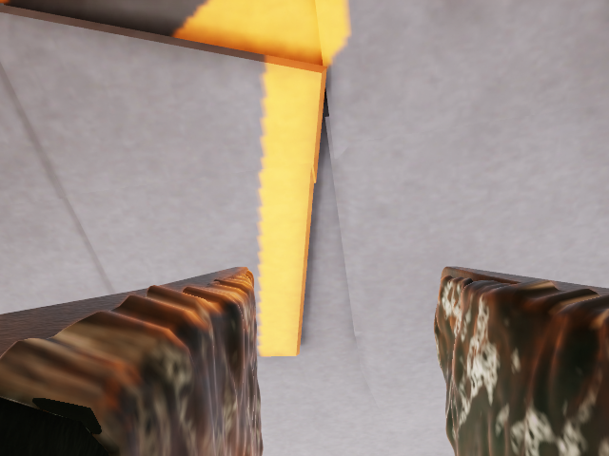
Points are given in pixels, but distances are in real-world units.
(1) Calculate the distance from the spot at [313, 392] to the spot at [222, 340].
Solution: approx. 14.8 centimeters
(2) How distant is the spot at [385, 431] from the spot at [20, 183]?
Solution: approx. 16.4 centimeters
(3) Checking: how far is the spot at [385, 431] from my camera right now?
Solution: approx. 18.9 centimeters
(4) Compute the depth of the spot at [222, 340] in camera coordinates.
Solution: approx. 3.8 centimeters
